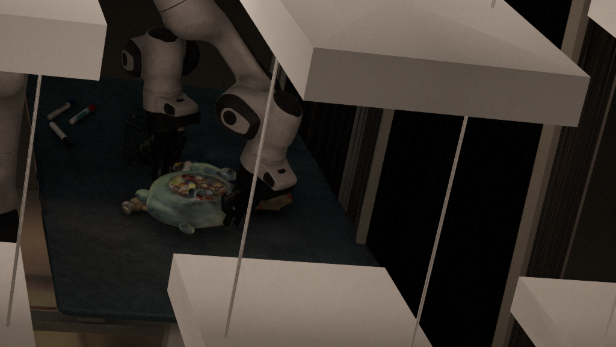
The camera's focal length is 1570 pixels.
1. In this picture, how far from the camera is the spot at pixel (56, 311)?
Roughly 4.54 m
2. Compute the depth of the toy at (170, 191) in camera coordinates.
Roughly 3.47 m
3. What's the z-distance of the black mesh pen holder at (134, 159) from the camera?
Roughly 3.85 m
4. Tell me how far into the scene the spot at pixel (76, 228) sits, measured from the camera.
Roughly 3.44 m
